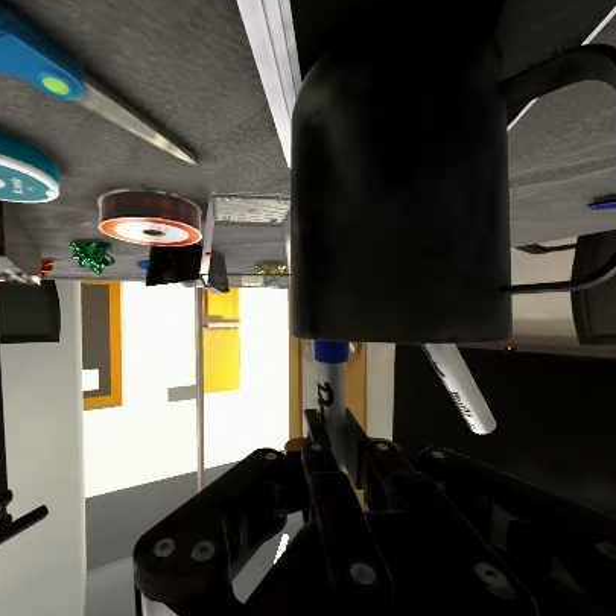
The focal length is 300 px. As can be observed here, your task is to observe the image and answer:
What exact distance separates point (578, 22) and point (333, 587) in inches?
7.25

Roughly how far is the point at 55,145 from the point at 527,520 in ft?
0.966

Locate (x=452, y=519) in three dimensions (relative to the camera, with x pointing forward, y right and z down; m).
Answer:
(0.079, 0.034, 0.054)

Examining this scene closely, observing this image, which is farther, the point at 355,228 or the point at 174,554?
the point at 355,228

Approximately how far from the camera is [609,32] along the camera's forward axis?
6.07 inches

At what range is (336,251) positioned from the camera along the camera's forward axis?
0.340 feet

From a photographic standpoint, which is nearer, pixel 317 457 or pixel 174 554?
pixel 174 554

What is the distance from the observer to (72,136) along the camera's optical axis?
0.174 meters

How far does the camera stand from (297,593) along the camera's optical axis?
6.0 centimetres

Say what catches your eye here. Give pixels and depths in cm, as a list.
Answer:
- ribbon spool (142, 222): 26.1 cm
- black mug (381, 133): 10.0 cm

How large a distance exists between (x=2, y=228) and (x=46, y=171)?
11.4 cm

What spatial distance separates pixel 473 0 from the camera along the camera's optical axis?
4.39 inches

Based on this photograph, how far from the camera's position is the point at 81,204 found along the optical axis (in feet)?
0.900

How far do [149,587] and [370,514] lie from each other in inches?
2.32

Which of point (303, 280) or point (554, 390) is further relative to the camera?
point (554, 390)

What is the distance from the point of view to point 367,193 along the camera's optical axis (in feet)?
0.329

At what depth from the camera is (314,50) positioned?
120 millimetres

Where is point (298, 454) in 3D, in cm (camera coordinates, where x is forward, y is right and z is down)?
(12.0, -0.7, 6.1)
